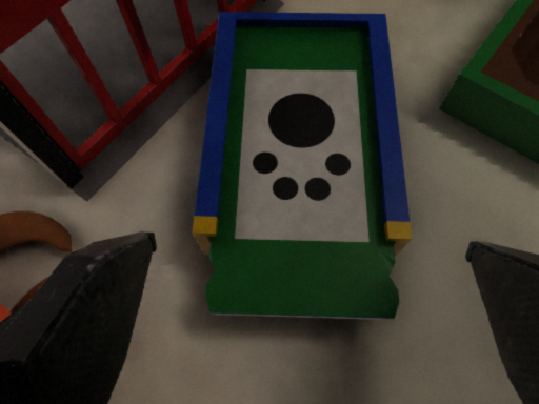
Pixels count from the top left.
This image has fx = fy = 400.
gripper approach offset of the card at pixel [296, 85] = 7 centimetres
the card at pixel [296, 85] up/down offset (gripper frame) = up by 3 centimetres
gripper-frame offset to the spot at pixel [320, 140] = right by 1 centimetre; up by 1 centimetre; forward by 5 centimetres
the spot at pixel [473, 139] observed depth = 17 centimetres
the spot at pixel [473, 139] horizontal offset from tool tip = right by 7 centimetres
